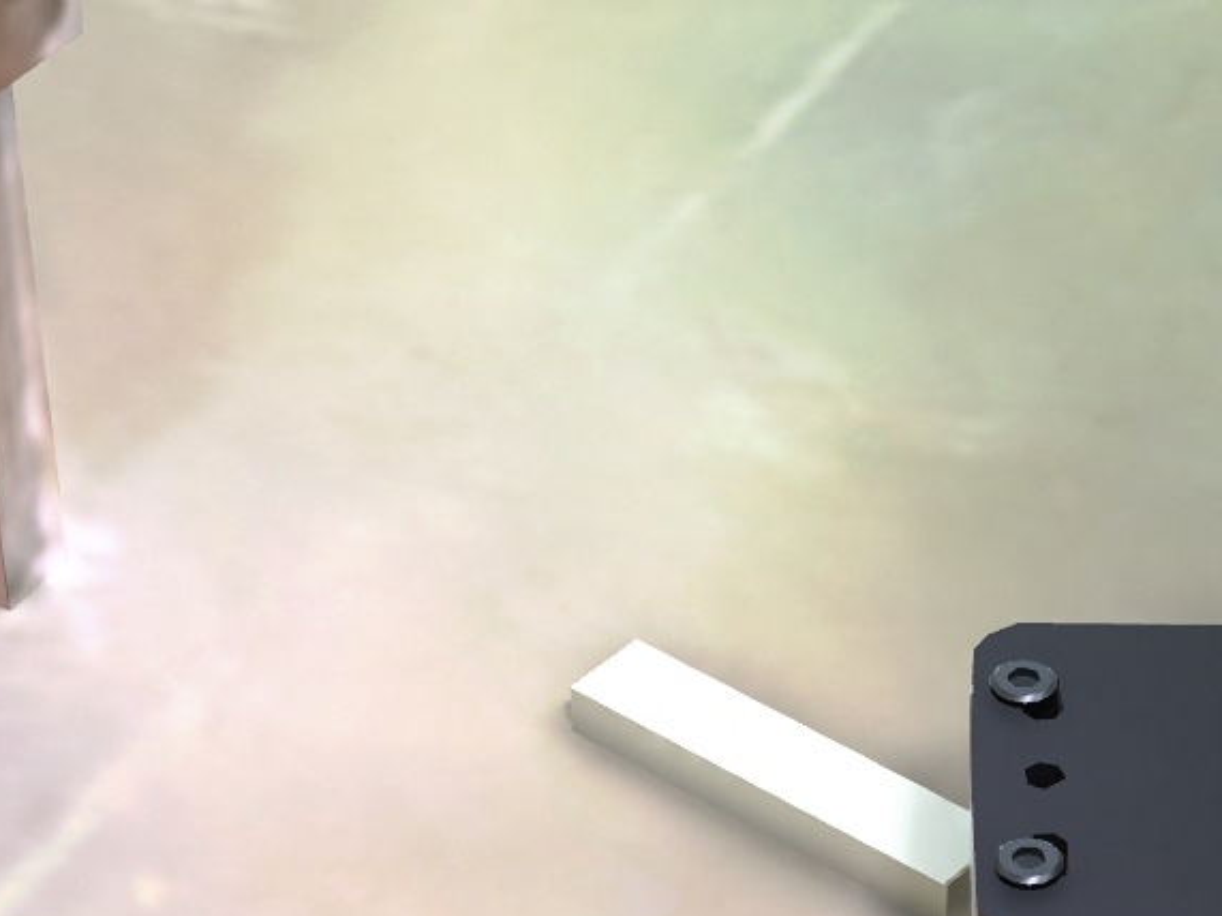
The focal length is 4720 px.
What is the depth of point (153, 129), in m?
0.907
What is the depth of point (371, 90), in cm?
91.6
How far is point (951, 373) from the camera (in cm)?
83.2
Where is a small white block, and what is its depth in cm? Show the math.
Location: (660, 728)
Opposite edges: (747, 825), (802, 723)
Apparent size = √((802 − 747)² + (825 − 723)²) = 116 px
True size ≈ 1.9 cm
Distance = focal length × true size / apparent size = 4720 × 1.9 / 116 = 77.3 cm
